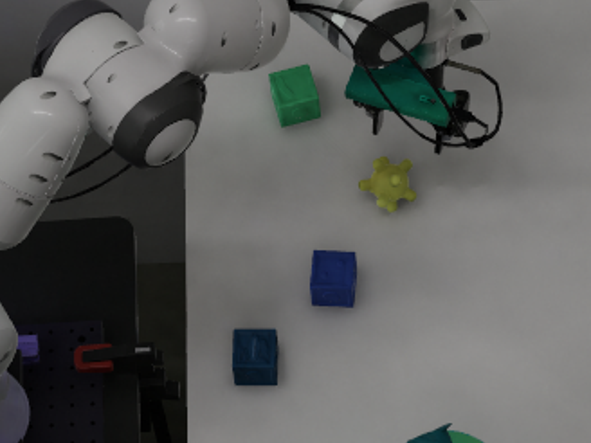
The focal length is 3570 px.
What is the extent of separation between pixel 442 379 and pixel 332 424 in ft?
0.494

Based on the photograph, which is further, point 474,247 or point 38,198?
point 474,247

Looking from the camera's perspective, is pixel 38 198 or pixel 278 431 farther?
pixel 278 431

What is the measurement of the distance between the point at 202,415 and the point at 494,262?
1.392 feet

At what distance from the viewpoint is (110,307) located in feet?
14.607

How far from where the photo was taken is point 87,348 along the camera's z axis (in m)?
4.388

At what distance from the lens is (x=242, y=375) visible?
4478 millimetres

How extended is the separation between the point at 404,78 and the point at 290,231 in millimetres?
369

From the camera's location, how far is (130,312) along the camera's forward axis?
14.589 feet

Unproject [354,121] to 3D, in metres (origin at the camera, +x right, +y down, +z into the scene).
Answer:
(0.077, -0.131, 4.671)

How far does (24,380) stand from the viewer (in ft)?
14.433

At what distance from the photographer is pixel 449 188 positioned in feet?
15.146

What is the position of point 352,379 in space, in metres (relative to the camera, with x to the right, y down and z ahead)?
(0.072, 0.199, 4.499)

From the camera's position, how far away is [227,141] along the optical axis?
183.80 inches

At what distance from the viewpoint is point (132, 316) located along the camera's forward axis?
14.581ft

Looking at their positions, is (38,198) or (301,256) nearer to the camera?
(38,198)

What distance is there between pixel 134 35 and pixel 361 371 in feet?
2.338
